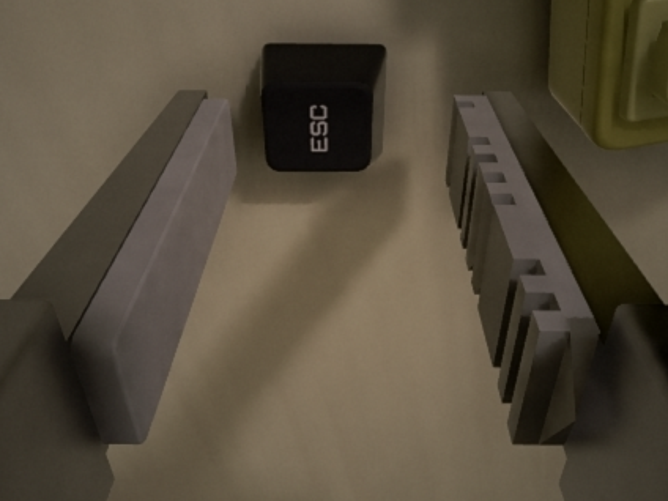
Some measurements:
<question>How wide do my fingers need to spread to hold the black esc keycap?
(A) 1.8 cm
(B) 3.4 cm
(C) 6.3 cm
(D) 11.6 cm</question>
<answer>(A)</answer>
